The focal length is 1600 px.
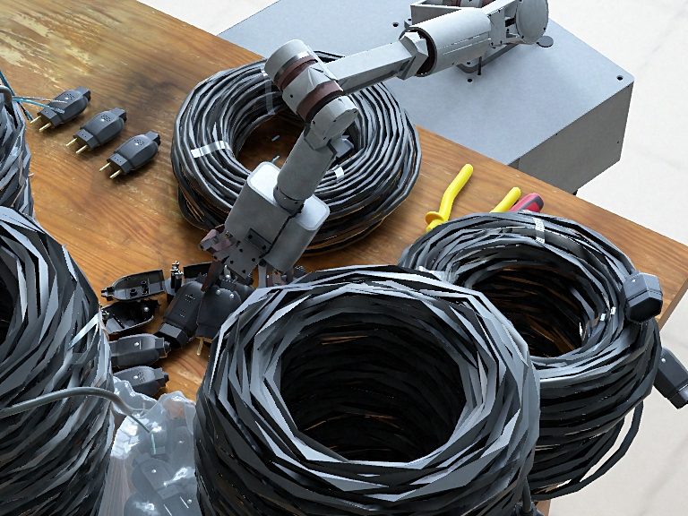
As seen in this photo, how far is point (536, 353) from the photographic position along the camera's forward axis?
72.03 inches

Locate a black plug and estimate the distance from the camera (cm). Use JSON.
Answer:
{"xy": [141, 155], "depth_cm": 201.7}

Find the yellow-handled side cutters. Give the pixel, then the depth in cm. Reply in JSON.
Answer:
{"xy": [466, 171], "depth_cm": 200.1}

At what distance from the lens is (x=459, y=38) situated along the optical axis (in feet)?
5.391

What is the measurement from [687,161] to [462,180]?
1.241m

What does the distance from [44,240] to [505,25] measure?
57.7cm

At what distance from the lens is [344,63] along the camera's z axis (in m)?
1.545

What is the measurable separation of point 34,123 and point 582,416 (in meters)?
0.864

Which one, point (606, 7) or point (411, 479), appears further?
point (606, 7)

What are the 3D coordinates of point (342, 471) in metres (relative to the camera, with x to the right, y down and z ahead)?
(-0.001, 0.174, 1.303)

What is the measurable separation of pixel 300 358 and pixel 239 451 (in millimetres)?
201

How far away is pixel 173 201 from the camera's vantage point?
1994 mm

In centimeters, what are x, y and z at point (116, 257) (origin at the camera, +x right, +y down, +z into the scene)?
(-27.4, -0.1, 193.4)

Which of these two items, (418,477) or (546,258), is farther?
(546,258)

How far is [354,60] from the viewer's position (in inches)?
61.22

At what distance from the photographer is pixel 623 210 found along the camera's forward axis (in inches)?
119.40

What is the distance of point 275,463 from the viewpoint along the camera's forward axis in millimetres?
1312

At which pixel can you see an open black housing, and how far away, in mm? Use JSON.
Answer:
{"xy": [154, 279], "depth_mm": 1886}

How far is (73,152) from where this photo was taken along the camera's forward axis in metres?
2.050

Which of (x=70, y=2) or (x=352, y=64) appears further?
(x=70, y=2)
